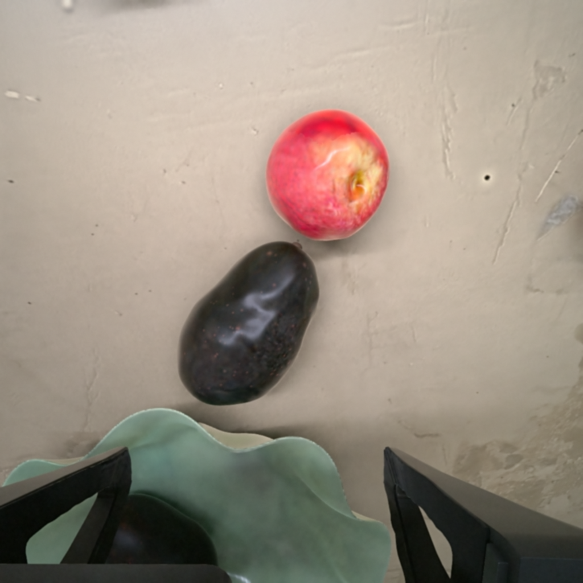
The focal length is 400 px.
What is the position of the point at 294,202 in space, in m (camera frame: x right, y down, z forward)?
(0.001, -0.037, 0.167)

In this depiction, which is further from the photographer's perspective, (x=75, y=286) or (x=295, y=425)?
(x=295, y=425)

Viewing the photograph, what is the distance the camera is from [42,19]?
0.590ft

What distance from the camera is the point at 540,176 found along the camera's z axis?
214 millimetres

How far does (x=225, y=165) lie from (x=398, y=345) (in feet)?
0.48

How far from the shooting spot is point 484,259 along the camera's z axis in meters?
0.23

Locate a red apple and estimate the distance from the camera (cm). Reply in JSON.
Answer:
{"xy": [313, 152], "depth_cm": 15.8}

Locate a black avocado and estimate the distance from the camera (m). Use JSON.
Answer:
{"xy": [256, 343], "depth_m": 0.178}

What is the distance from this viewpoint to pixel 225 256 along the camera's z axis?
0.733 feet

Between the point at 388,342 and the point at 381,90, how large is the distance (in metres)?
0.14

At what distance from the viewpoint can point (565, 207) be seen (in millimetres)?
221

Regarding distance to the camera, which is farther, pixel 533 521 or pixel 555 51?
pixel 555 51

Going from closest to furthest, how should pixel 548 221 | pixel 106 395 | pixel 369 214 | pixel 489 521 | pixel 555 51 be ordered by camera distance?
pixel 489 521
pixel 369 214
pixel 555 51
pixel 548 221
pixel 106 395

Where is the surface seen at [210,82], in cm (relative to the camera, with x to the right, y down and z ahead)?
(-3.9, -10.0, 19.2)

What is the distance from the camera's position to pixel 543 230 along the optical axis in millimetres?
226

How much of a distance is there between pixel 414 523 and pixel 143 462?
0.20m

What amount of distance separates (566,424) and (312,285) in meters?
0.22

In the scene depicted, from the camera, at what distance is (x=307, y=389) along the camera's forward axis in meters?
0.26

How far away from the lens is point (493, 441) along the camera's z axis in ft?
0.92
